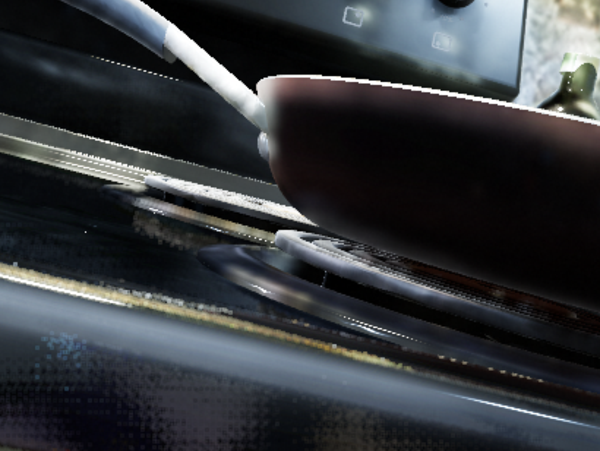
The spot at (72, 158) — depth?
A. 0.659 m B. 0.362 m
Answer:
A. 0.659 m
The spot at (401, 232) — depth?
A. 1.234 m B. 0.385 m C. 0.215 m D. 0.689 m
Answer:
C. 0.215 m
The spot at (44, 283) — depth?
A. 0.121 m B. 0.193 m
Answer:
A. 0.121 m
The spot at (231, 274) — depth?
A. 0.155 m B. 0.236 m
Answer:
B. 0.236 m
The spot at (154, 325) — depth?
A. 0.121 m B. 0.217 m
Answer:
A. 0.121 m
